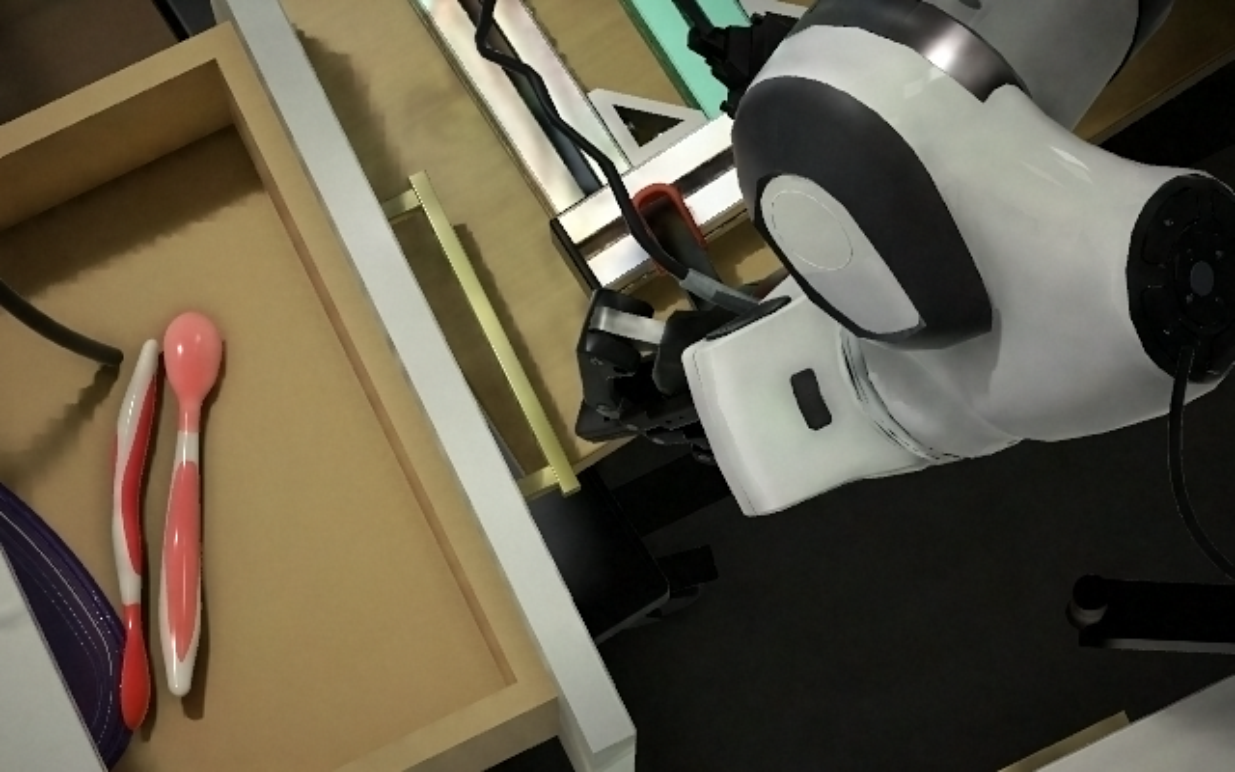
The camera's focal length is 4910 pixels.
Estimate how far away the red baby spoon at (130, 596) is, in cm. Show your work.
Physical size ≈ 15.3 cm
Endpoints: (127, 727), (136, 366)
Size in pixels = √((136 - 127)² + (727 - 366)²) = 361 px
Distance = focal length · physical size / size in pixels = 4910 · 15.3 / 361 = 208.1 cm
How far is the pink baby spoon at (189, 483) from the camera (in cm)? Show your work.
Physical size ≈ 16.3 cm
Endpoints: (185, 694), (193, 312)
Size in pixels = √((193 - 185)² + (694 - 312)²) = 382 px
Distance = focal length · physical size / size in pixels = 4910 · 16.3 / 382 = 209.5 cm
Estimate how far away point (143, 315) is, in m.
2.081
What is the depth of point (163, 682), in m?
2.049
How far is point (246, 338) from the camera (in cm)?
207.9
